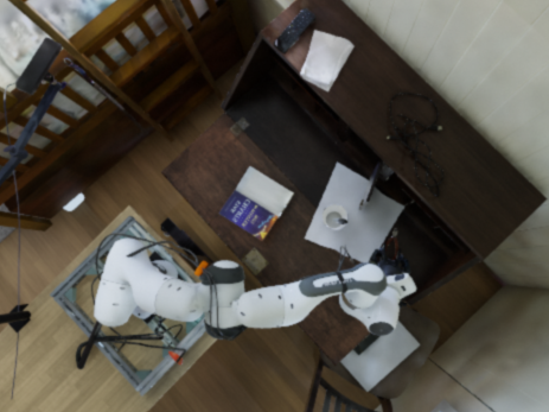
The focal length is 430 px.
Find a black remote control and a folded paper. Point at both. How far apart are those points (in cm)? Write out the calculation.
Black remote control: at (293, 31), depth ≈ 137.1 cm
Folded paper: at (319, 57), depth ≈ 138.0 cm
Offset across the image ≈ 11.6 cm
Depth offset = 138.0 - 137.1 = 0.9 cm
Total distance = √(offset across the image² + depth offset²) = √(11.6² + 0.9²) = 11.6 cm
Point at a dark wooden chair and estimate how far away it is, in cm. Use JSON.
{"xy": [383, 391], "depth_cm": 182.7}
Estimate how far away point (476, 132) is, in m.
1.331
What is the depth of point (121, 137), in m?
2.288
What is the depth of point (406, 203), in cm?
156.4
